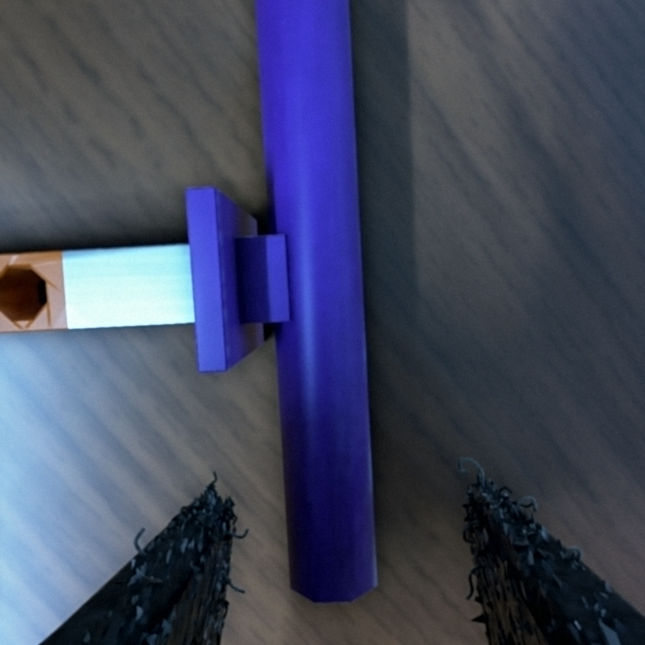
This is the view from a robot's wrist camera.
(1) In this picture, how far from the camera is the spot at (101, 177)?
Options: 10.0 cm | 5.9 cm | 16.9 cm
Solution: 10.0 cm
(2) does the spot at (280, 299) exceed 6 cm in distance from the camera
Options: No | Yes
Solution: Yes
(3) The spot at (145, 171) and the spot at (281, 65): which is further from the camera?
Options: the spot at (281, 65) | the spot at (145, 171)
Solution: the spot at (145, 171)
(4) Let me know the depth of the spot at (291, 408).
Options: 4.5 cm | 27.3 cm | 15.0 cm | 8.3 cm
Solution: 8.3 cm
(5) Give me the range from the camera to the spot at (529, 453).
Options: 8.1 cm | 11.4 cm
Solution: 11.4 cm
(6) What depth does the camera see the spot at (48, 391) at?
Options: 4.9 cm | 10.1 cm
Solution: 10.1 cm
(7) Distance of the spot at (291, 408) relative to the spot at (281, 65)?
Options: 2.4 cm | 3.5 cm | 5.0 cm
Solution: 5.0 cm
